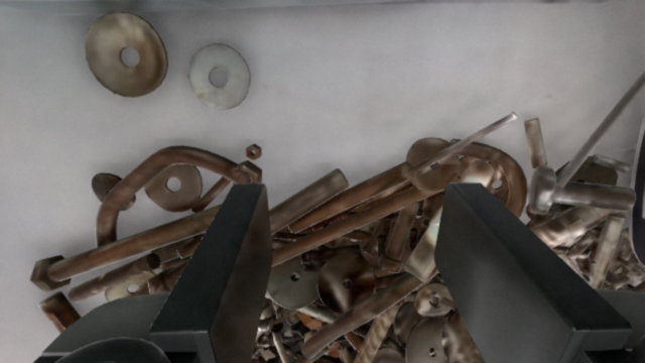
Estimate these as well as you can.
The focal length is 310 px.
**Work out how far the large rusty bolt at pixel (138, 244) is from the flat washer at pixel (235, 63). In cm, please.**
9.2 cm

**I'd like the distance from the camera to the large rusty bolt at pixel (138, 244). In cm, please.**
14.1 cm

**Compute the depth of the flat washer at pixel (235, 63) in camera coordinates. In cm, please.**
13.6 cm

**how far between pixel (116, 205) and the brown washer at pixel (152, 64)
In cm, please.**
6.6 cm

**How far does the camera sit from the brown washer at pixel (152, 64)? In cm, please.**
13.5 cm

**What distance is pixel (386, 106) from the camera at? In cm, please.**
14.5 cm

**Tell me how far it is between pixel (386, 106) and pixel (497, 318). In cm, please.**
11.1 cm

**depth from camera for pixel (116, 205)
In cm, please.**
14.4 cm

